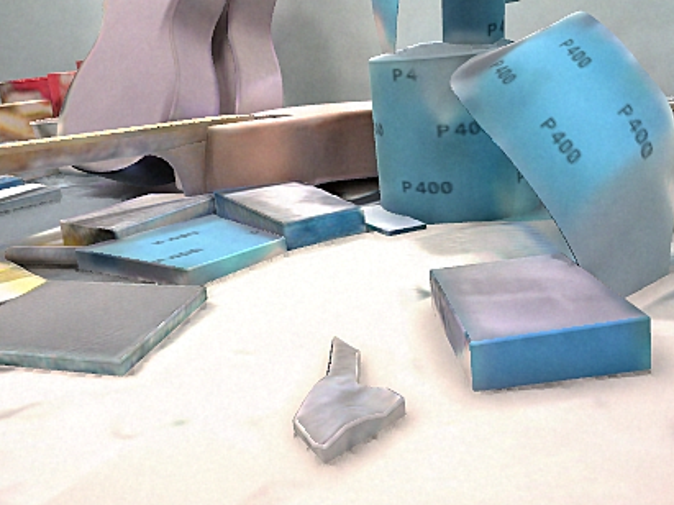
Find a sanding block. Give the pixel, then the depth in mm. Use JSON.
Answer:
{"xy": [561, 313], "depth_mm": 331}

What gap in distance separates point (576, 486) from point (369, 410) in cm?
8.3

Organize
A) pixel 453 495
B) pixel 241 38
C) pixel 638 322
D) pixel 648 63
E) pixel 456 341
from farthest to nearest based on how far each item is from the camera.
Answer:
pixel 241 38, pixel 648 63, pixel 456 341, pixel 638 322, pixel 453 495

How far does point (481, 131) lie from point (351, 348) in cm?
26.0

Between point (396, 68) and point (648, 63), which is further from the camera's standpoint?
point (648, 63)

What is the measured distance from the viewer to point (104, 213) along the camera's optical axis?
651 millimetres

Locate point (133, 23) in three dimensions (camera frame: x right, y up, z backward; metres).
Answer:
(-0.227, 0.256, -0.847)

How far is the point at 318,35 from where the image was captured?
979 mm

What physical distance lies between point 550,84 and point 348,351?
8.70 inches

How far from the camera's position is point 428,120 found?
568 millimetres

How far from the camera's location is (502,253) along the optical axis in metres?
0.500

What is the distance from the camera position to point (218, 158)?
66.6 centimetres

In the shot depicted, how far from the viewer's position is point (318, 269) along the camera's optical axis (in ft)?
1.671

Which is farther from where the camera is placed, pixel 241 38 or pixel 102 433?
pixel 241 38

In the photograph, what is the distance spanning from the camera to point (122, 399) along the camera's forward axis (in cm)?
35.4

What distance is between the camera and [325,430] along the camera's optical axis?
29.3 cm

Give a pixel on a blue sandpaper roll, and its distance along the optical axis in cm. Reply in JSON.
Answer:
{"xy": [579, 84], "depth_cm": 45.5}

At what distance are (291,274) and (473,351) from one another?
0.688ft

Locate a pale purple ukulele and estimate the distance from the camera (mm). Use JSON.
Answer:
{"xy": [143, 41], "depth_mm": 828}

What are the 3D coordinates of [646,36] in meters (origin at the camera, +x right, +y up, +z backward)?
(0.289, 0.201, -0.694)
